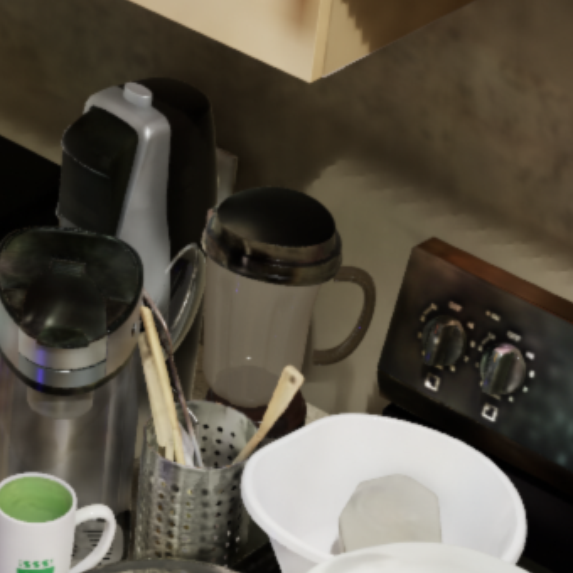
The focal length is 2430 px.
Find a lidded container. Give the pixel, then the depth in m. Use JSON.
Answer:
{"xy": [260, 230], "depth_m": 2.437}

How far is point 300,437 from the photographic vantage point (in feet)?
8.08

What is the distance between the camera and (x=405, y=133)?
2.60 m

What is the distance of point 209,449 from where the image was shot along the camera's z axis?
2543mm

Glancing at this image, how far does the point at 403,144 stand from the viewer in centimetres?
261.1

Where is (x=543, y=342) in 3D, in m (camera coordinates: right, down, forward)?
(0.256, 0.057, 2.440)

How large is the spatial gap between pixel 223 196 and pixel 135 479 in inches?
13.74

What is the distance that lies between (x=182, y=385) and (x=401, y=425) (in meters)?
0.33

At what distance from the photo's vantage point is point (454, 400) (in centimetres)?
250.9

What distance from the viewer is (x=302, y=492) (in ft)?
8.15

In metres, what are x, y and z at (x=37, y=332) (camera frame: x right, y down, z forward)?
(-0.242, 0.045, 2.357)

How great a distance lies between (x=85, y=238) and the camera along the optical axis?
8.178ft

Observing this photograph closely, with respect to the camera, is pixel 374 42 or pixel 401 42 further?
pixel 401 42

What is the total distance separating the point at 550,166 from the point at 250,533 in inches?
19.52

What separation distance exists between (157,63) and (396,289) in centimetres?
38.8

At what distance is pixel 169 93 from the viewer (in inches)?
101.55
